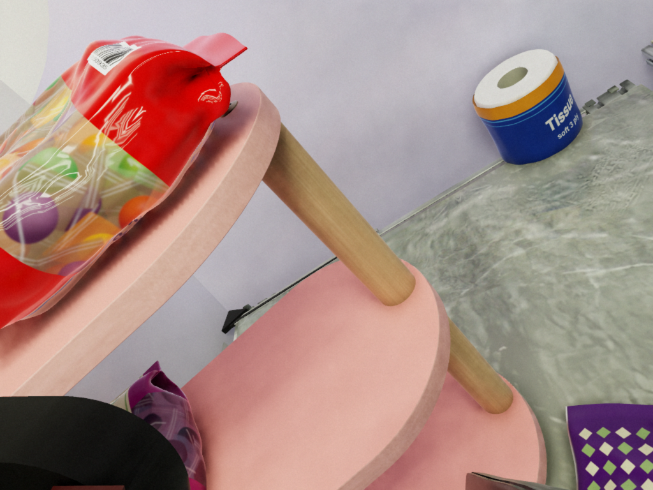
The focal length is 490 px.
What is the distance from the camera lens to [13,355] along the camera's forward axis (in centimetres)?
21.4

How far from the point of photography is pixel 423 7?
1.982 feet

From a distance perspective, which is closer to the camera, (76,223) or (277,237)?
(76,223)

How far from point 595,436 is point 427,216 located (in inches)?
14.82

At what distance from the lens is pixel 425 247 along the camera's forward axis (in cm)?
65.8

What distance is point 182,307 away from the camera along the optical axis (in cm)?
78.1

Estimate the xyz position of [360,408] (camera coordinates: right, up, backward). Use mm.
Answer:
(21, -98, -297)

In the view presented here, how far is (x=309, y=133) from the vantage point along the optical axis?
70.7 cm

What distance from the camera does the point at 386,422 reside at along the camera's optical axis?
0.280 metres

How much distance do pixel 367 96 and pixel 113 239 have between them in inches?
20.37

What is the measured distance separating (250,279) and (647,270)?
576 millimetres

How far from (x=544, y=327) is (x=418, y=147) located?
0.333 metres

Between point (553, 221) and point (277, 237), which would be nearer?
point (553, 221)

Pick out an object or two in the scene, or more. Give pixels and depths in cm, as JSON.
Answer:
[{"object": "roll", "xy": [509, 106], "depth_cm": 56.8}]

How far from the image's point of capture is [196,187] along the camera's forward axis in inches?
8.16

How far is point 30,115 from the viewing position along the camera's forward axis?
9.98 inches

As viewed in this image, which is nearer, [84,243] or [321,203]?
[84,243]

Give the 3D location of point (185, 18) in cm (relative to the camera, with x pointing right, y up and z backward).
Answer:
(-18.1, 29.0, -63.2)
